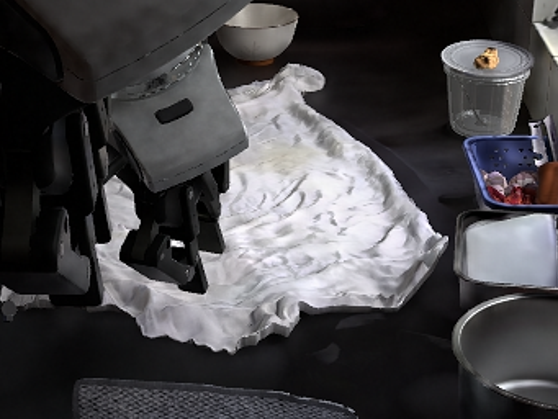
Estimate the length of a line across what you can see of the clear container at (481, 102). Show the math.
Physical size ≈ 7.7 cm
Edge pixels: (448, 100), (520, 105)
Apparent size = sqrt((520 - 448)^2 + (105 - 100)^2) = 72 px
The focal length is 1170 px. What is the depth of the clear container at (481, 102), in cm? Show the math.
Depth = focal length * physical size / apparent size = 1170 * 7.7 / 72 = 125.1 cm
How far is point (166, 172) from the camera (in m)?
0.647
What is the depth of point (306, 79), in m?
1.392
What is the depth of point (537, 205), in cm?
98.2
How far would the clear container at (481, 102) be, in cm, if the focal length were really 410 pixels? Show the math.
Depth = focal length * physical size / apparent size = 410 * 7.7 / 72 = 43.8 cm
